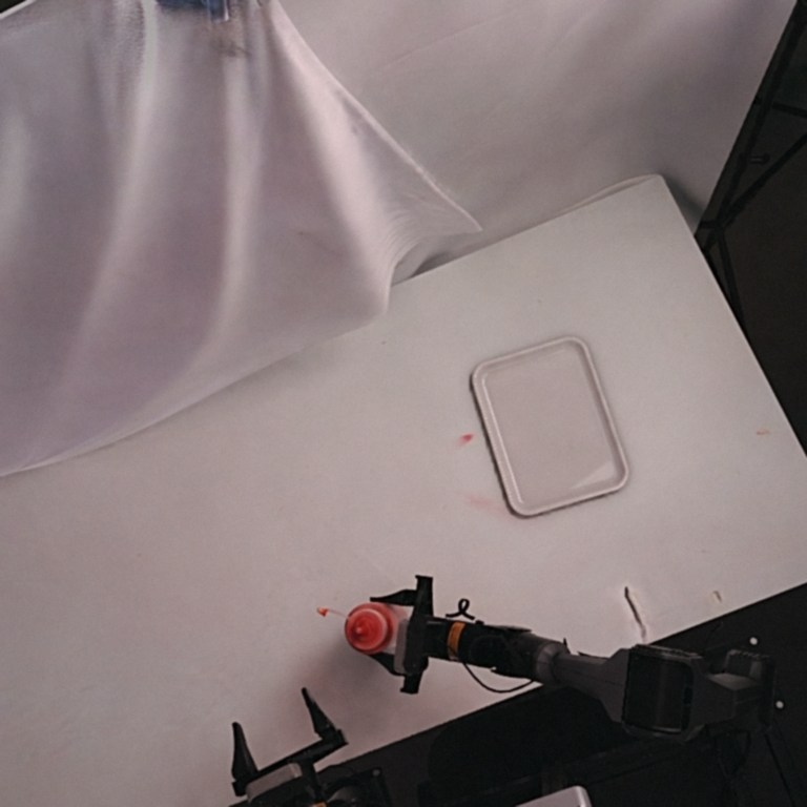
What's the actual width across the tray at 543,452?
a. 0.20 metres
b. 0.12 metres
a

